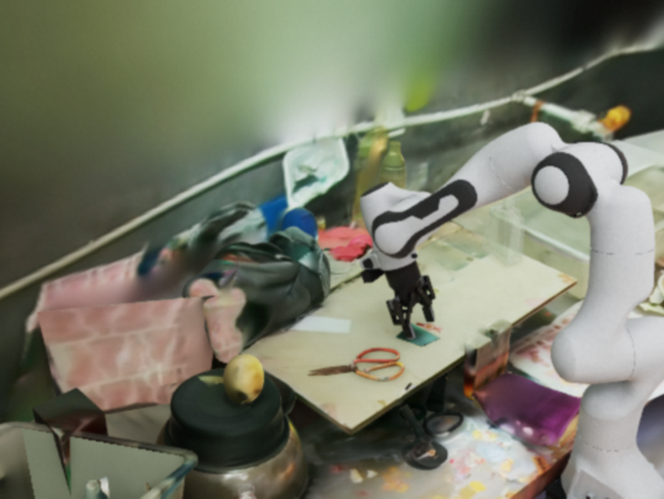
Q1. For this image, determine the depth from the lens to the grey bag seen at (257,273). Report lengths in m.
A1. 2.11

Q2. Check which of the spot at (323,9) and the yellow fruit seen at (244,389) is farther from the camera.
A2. spot at (323,9)

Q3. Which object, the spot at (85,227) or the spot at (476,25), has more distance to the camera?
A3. spot at (476,25)

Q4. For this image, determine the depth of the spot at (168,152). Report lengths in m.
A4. 2.10

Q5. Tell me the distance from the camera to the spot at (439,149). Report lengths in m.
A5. 2.77

